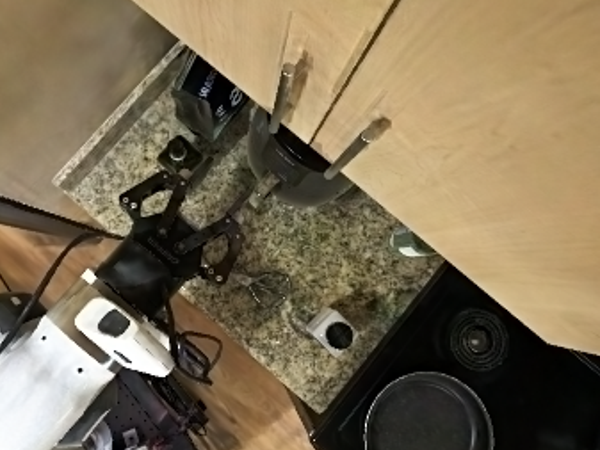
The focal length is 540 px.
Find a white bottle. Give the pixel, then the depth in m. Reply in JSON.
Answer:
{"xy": [330, 324], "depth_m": 1.147}

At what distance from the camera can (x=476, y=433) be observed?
124.6 centimetres

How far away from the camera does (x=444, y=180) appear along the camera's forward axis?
52.6cm

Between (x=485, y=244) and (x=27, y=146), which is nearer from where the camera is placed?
(x=485, y=244)

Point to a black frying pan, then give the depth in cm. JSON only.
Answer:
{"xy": [413, 441], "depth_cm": 123.5}

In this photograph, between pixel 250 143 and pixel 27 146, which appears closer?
pixel 27 146

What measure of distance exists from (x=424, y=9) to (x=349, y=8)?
2.72 inches

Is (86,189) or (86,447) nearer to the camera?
(86,447)

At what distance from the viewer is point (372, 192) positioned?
711 millimetres

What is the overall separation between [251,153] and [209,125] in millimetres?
123

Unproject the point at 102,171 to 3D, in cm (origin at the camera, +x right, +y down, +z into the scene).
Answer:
(-48.9, -13.2, 125.8)

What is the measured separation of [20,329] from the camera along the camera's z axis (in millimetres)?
523

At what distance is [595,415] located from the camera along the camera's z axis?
4.323 ft

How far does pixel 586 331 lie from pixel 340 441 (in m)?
0.75

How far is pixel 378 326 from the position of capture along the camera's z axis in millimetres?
1315

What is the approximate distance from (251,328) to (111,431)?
1.466 feet

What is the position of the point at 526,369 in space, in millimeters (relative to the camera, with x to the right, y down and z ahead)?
(507, 328, 1307)

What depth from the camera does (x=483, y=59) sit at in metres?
0.34

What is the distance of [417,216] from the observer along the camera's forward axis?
0.67 m
